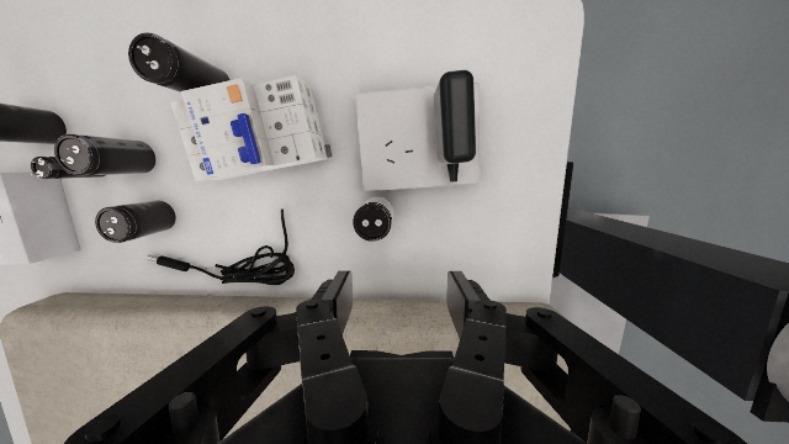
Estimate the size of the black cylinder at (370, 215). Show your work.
Physical size ~ 2.9 cm
Opposite edges: (361, 206), (388, 233)
Size in the image = sqrt((388 - 361)**2 + (233 - 206)**2) = 38 px
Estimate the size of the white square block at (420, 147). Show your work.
Physical size ~ 7.8 cm
Opposite edges: (416, 87), (424, 187)
Size in the image = sqrt((424 - 416)**2 + (187 - 87)**2) = 100 px
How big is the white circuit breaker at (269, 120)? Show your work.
Physical size ~ 10.5 cm
Opposite edges: (182, 138), (318, 111)
Size in the image = sqrt((318 - 182)**2 + (138 - 111)**2) = 139 px
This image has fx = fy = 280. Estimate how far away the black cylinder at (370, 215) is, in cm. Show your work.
Depth = focal length * physical size / size in the image = 280 * 2.9 / 38 = 21.4 cm
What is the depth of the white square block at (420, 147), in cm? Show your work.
Depth = focal length * physical size / size in the image = 280 * 7.8 / 100 = 21.8 cm
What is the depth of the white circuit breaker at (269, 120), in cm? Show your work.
Depth = focal length * physical size / size in the image = 280 * 10.5 / 139 = 21.2 cm
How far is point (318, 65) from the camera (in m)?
0.24
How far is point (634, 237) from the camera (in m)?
0.53
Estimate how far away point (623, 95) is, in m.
0.89
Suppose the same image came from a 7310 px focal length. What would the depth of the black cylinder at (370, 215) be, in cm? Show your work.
Depth = focal length * physical size / size in the image = 7310 * 2.9 / 38 = 557.9 cm
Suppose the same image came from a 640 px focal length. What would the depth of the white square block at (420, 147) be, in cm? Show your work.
Depth = focal length * physical size / size in the image = 640 * 7.8 / 100 = 49.9 cm
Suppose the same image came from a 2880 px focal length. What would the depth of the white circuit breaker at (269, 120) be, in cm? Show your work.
Depth = focal length * physical size / size in the image = 2880 * 10.5 / 139 = 217.6 cm
